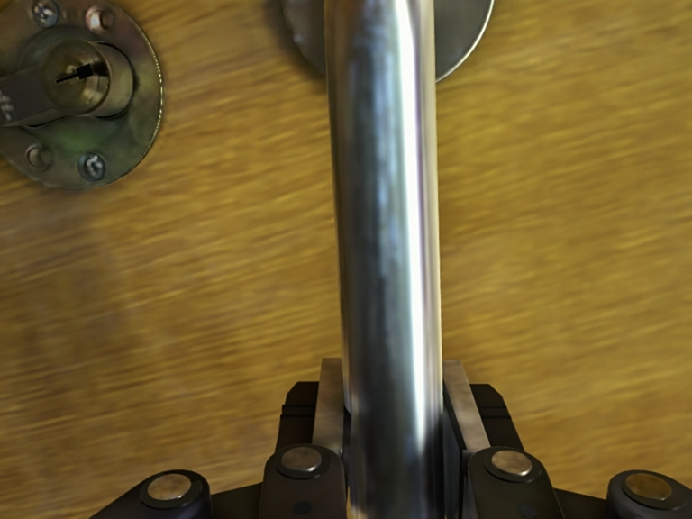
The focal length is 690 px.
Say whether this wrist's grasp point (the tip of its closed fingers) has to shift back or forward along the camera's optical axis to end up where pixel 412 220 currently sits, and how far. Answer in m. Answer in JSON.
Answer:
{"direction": "back", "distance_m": 0.038}

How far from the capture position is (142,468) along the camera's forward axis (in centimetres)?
19.1

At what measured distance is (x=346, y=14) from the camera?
106mm

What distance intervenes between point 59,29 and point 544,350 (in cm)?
14.3

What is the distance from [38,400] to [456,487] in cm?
12.8

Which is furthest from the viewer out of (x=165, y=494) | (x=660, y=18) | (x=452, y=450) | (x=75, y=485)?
(x=75, y=485)

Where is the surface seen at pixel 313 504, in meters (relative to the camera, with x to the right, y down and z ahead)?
(-0.004, 0.033, 0.094)

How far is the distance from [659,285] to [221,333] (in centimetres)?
11.1

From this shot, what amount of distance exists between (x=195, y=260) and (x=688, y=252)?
122mm

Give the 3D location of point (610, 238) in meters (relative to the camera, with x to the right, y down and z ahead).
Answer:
(0.064, -0.005, 0.166)

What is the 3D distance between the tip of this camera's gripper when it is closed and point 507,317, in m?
0.04

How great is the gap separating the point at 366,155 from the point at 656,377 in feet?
0.35

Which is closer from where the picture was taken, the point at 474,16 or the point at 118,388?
the point at 474,16

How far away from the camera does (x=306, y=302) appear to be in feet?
0.58

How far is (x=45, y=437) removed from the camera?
19.2 cm

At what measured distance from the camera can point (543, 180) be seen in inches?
6.47

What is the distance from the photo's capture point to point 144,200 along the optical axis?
0.574 ft

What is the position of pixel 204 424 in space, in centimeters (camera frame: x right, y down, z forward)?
(-3.9, 4.5, 18.7)

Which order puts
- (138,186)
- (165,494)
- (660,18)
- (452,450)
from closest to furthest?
(165,494) → (452,450) → (660,18) → (138,186)

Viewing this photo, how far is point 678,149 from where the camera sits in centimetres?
16.0

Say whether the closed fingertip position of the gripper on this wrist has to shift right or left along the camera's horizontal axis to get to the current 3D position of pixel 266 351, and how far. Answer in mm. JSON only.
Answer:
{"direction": "left", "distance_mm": 30}

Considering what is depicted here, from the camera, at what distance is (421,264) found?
0.371 ft

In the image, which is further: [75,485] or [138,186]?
[75,485]

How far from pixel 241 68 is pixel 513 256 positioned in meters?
0.08

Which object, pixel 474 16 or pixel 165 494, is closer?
pixel 165 494

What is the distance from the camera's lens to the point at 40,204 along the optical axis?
178mm

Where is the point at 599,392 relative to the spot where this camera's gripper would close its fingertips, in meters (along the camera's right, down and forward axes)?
(0.055, 0.003, 0.025)
